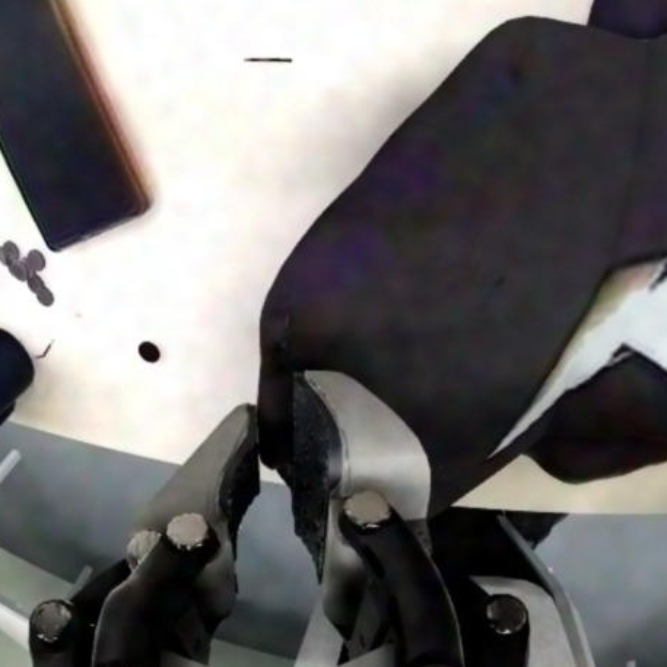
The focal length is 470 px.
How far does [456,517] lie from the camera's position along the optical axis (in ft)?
2.049

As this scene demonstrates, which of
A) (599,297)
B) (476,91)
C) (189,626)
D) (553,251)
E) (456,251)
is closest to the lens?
(189,626)

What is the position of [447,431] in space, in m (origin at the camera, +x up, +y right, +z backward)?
(-0.037, 0.044, -0.175)

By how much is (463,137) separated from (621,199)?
0.090 metres

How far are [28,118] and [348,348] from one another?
19.9 cm

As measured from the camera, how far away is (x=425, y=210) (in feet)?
0.378

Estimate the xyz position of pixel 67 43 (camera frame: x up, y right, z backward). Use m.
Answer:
(0.134, -0.117, -0.159)

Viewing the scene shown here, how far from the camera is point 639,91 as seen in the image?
13.0 centimetres

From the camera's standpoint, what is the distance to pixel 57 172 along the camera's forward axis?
0.649 feet

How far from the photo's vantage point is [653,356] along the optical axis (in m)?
0.190

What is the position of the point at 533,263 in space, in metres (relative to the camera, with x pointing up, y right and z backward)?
(0.023, 0.067, -0.146)

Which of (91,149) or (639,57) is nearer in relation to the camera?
(639,57)

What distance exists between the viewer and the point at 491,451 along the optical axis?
204 mm

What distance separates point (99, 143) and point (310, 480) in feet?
0.587

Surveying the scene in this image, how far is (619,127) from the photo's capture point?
134mm

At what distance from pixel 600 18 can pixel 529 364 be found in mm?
140

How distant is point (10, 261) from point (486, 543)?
25.41 inches

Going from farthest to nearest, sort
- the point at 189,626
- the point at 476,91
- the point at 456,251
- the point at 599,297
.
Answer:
the point at 599,297 > the point at 456,251 > the point at 476,91 > the point at 189,626

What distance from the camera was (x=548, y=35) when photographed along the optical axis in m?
0.103

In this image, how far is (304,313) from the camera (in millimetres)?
118

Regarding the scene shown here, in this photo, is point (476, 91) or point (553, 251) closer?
point (476, 91)

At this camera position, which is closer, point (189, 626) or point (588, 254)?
point (189, 626)
